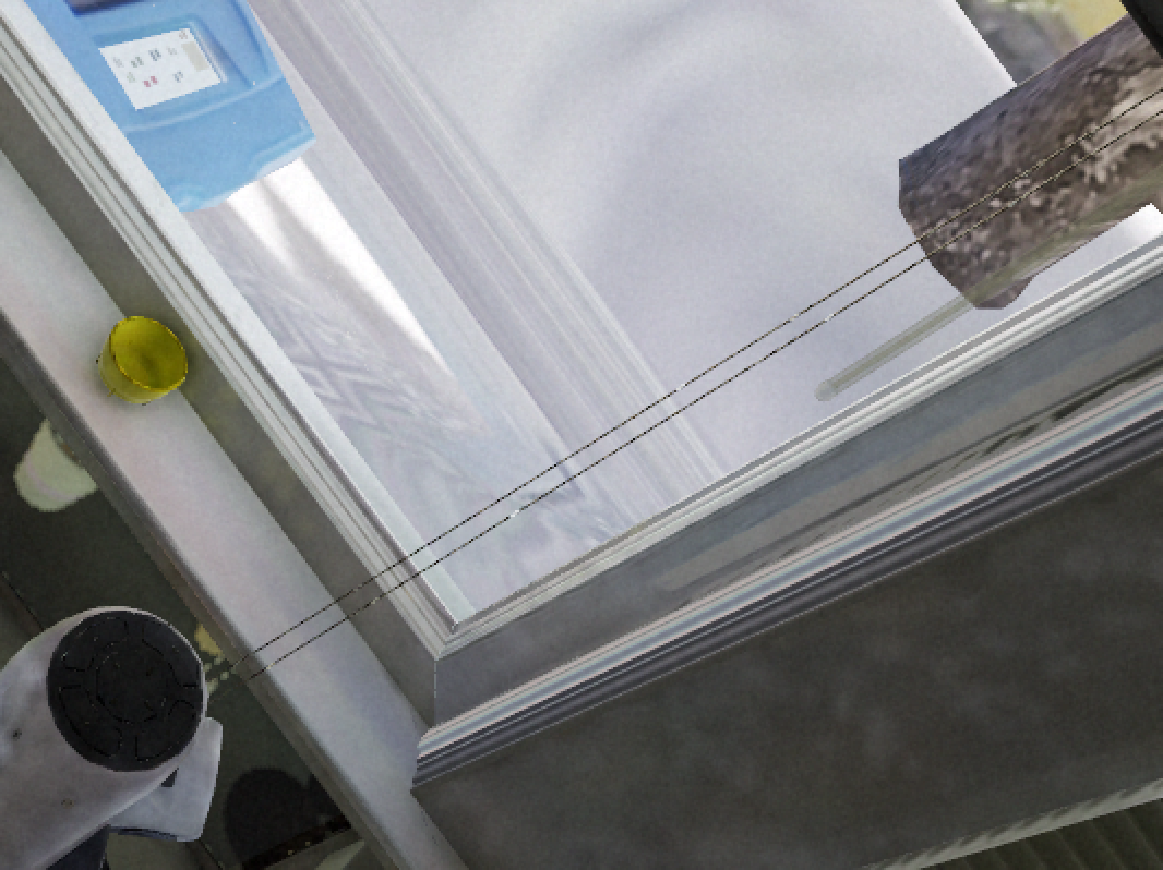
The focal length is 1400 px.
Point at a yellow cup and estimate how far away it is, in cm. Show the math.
Location: (127, 345)
Opposite edges: (120, 321), (158, 398)
Size in the image = √((158 - 120)² + (398 - 321)²) = 86 px
Physical size ≈ 6.1 cm
Depth = focal length · physical size / size in the image = 1400 · 6.1 / 86 = 99.3 cm
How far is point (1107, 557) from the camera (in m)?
0.648
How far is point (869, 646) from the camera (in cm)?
73.4
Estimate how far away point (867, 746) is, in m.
0.761
